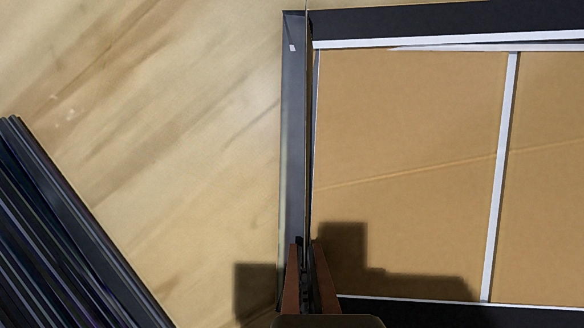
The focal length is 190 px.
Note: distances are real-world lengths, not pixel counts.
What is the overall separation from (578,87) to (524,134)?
0.033m

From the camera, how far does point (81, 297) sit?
0.124 metres

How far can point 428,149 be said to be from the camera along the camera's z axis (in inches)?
4.21

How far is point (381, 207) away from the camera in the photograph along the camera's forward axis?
0.112 meters

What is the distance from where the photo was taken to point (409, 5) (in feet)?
0.326

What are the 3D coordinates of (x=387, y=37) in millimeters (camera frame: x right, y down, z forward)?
(51, -68, 101)

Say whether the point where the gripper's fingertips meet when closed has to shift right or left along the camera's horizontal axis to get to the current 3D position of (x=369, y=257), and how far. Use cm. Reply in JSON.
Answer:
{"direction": "right", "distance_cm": 4.1}

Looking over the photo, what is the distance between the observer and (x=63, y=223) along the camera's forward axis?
0.133 metres

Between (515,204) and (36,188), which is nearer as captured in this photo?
(515,204)

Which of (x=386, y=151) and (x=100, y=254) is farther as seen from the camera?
(x=100, y=254)

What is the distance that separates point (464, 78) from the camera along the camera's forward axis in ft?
0.333

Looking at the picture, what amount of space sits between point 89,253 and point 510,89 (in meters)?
0.285

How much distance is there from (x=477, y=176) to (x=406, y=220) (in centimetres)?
4.6

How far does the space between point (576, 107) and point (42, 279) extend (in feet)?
1.050

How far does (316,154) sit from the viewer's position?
0.112 m

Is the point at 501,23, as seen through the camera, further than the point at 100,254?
No

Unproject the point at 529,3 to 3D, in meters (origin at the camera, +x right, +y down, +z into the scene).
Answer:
(0.120, -0.081, 0.095)

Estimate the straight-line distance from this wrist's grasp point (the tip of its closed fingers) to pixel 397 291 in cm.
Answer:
6.3

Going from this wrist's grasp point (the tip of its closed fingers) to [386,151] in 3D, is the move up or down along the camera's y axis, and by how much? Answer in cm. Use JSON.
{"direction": "up", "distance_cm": 6.5}

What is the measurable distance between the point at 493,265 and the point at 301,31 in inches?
6.99

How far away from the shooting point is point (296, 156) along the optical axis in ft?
0.376

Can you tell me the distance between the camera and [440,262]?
0.371ft

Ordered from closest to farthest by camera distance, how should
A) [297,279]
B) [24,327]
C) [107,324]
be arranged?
[297,279]
[24,327]
[107,324]

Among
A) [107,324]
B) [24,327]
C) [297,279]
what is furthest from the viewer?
[107,324]

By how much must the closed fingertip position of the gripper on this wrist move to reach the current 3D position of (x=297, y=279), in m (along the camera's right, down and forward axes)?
(-0.005, -0.006, -0.025)

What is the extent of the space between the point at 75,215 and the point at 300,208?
159 millimetres

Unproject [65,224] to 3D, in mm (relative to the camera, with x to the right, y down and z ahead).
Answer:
(-161, 43, 133)
